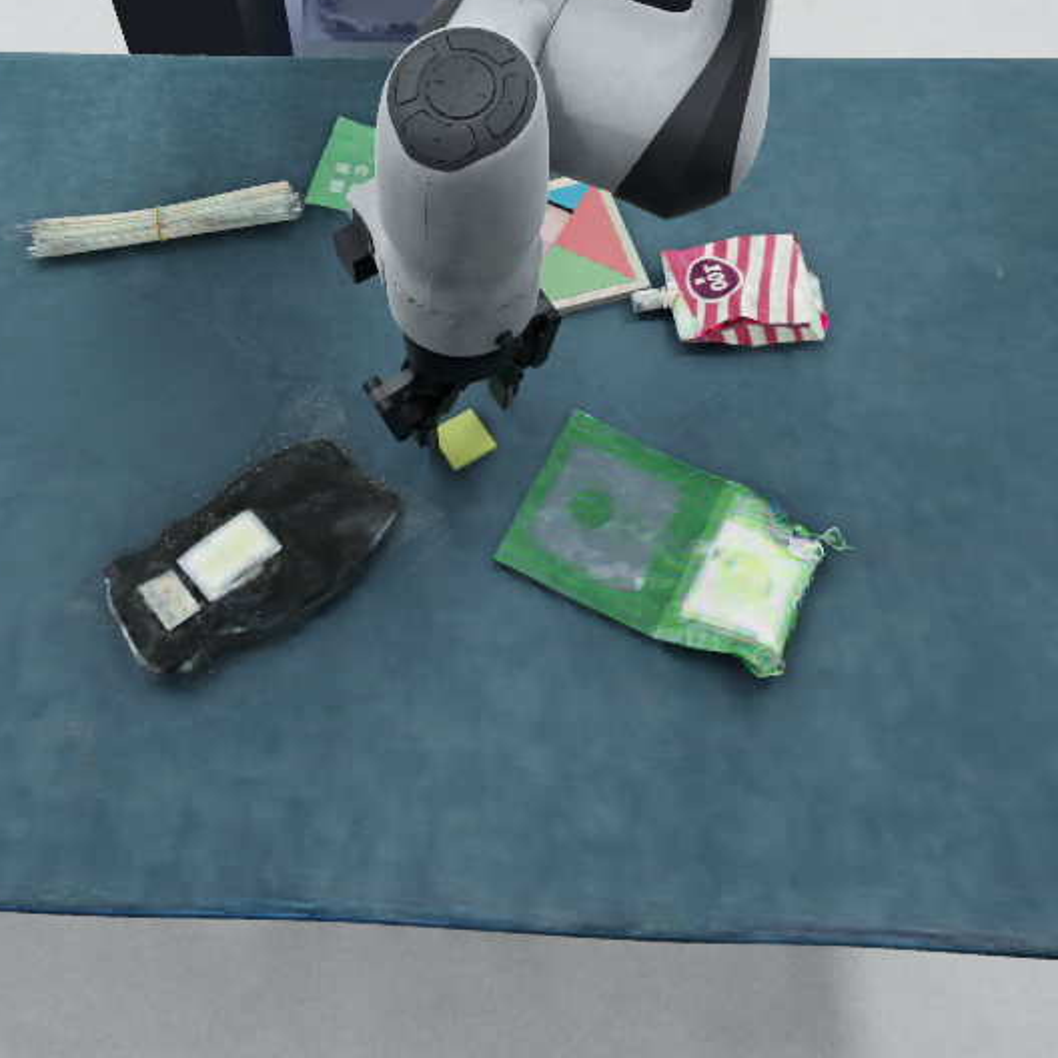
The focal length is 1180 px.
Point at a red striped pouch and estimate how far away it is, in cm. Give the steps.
Position in the image: (708, 279)
Edges: (661, 299), (819, 284)
Size in the image = √((819 - 661)² + (299 - 284)²) = 159 px
True size ≈ 12.6 cm
Depth = focal length · true size / size in the image = 1180 · 12.6 / 159 = 93.5 cm
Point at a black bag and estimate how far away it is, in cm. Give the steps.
Position in the image: (233, 562)
Edges: (124, 653), (370, 458)
Size in the image = √((370 - 124)² + (653 - 458)²) = 314 px
True size ≈ 21.5 cm
Depth = focal length · true size / size in the image = 1180 · 21.5 / 314 = 80.8 cm
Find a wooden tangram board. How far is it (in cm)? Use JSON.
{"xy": [612, 293], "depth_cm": 90.6}
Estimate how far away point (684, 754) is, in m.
0.76
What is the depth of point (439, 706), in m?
0.77
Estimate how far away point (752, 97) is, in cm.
58.0
